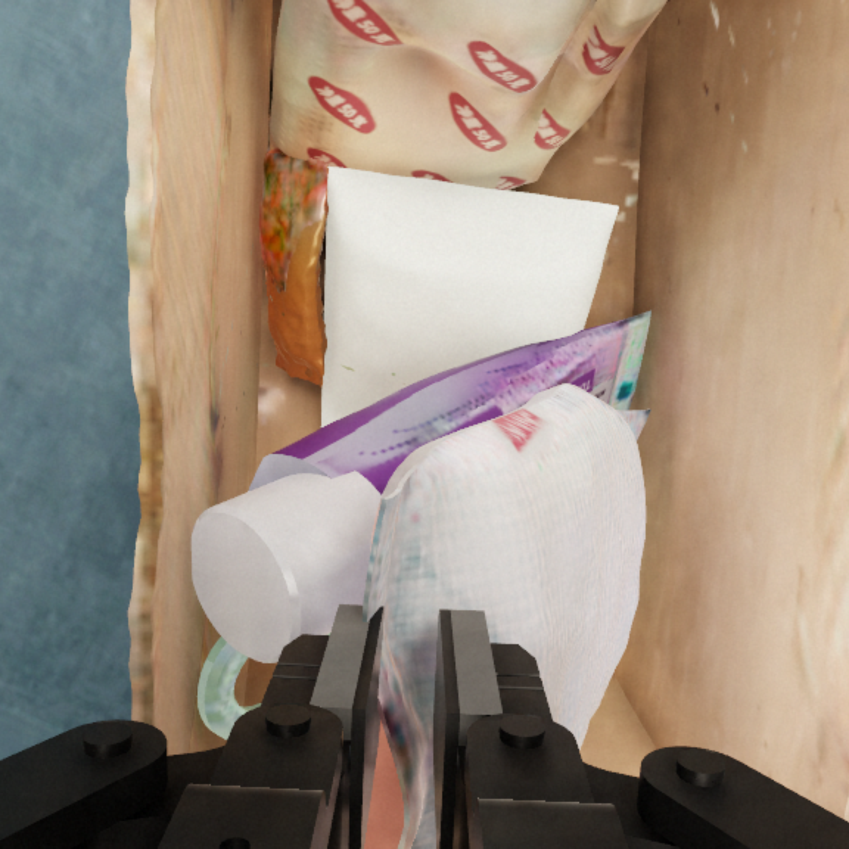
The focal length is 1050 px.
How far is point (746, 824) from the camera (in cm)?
9.9
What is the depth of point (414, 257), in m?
0.275
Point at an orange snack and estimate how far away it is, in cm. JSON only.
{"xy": [283, 220], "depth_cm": 29.8}
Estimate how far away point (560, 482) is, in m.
0.197
